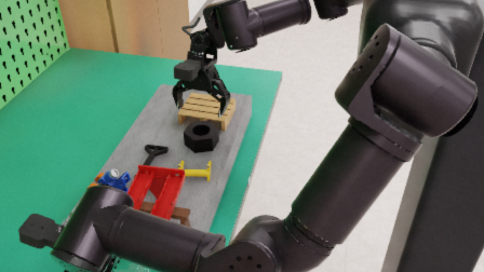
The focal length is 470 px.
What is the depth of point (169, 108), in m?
1.458
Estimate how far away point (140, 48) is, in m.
2.316
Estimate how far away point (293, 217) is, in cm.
62.1
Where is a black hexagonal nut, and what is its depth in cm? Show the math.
Pixel: (201, 143)
Edges: (183, 137), (219, 137)
Size in pixels = 219 - 183 = 36 px
Physical size ≈ 9.6 cm
Distance = focal length * physical size / size in pixels = 470 * 9.6 / 36 = 125.3 cm
